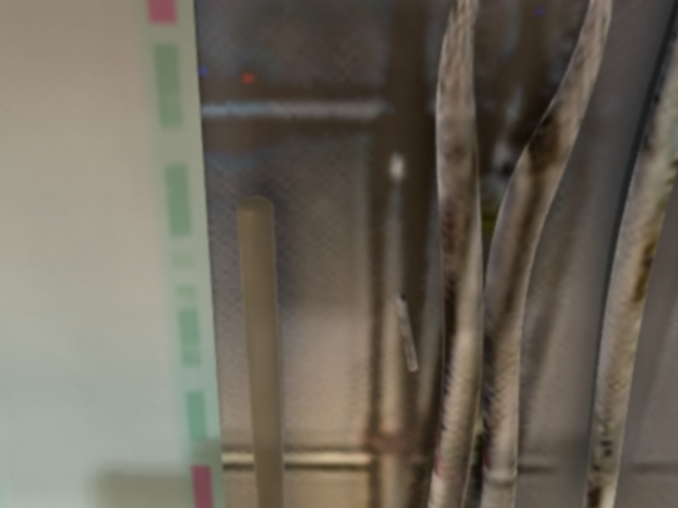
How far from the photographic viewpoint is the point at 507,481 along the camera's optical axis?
136 millimetres

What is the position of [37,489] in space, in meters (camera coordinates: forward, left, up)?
(0.141, 0.057, -0.044)

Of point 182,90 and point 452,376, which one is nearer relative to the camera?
point 182,90

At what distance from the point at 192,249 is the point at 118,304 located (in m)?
0.02

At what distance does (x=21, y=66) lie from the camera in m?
0.10

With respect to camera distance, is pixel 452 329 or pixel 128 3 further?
pixel 452 329

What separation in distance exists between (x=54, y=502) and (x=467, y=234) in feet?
0.31

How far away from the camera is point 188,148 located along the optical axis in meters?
0.11

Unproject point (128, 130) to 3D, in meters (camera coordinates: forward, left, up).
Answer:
(0.104, 0.029, 0.017)

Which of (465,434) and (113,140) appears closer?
(113,140)

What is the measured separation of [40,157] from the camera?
0.346 feet

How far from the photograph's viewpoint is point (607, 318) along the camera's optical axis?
121 millimetres

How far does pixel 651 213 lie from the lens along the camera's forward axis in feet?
0.35

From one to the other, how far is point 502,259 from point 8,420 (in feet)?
0.29

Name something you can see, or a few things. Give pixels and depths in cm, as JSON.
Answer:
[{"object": "flat paper pouch", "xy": [35, 88], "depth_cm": 10.0}, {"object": "slender metal instrument", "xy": [467, 331], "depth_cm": 11.8}, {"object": "beige dental probe", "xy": [264, 259], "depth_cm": 11.2}]

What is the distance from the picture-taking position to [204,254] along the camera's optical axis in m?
0.12

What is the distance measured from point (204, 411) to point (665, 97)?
0.09 m

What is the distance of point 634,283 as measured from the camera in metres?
0.11
